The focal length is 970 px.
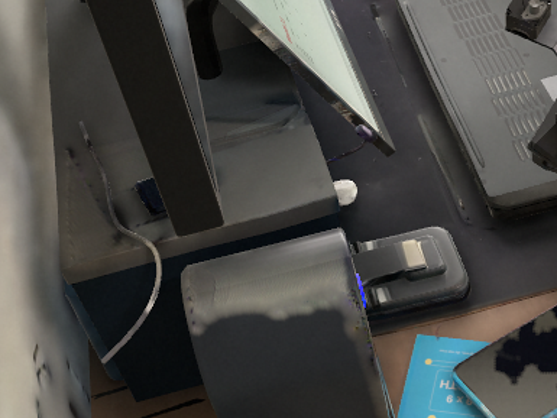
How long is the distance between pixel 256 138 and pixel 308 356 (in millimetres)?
193

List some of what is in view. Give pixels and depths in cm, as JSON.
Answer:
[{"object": "black speaker", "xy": [272, 363], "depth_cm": 60.8}, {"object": "monitor", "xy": [314, 51], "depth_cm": 78.2}]

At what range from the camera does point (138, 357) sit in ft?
2.48

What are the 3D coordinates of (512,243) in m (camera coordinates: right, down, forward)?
(0.205, 0.030, 0.837)

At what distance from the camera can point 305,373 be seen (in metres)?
0.61

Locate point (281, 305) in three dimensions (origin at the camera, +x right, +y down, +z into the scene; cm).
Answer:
(0.2, 6.1, 61.2)

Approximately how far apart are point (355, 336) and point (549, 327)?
0.745ft

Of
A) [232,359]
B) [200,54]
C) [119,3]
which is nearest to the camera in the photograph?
[119,3]

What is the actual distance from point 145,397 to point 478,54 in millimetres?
477

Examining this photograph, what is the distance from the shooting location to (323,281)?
61.5 cm

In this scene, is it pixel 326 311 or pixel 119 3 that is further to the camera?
pixel 326 311

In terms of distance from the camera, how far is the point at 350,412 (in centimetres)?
64.1

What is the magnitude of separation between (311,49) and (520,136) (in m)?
0.23

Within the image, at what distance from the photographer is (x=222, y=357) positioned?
0.61m

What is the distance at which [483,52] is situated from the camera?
97.6 centimetres

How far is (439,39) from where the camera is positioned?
1005 mm

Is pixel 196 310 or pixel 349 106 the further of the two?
pixel 349 106

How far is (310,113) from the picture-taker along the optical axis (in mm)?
1007
